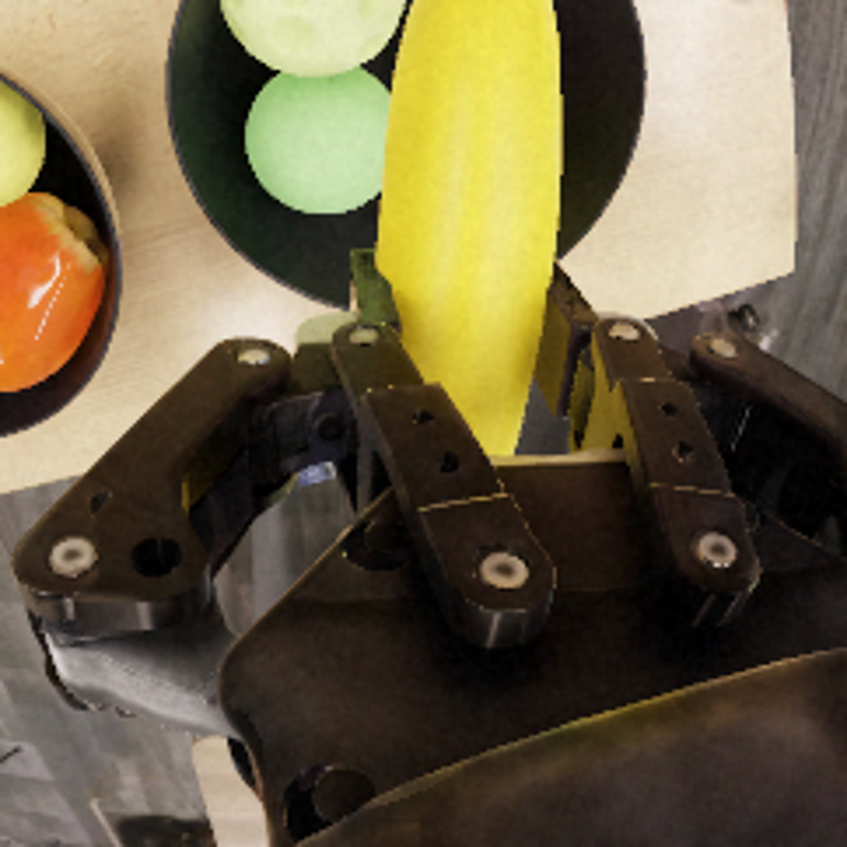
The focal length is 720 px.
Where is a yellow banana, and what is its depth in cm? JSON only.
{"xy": [495, 155], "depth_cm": 12.9}
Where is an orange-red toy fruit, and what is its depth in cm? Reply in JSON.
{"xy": [22, 281], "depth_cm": 24.7}
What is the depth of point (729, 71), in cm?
29.4
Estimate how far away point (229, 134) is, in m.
0.273
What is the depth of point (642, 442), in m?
0.089
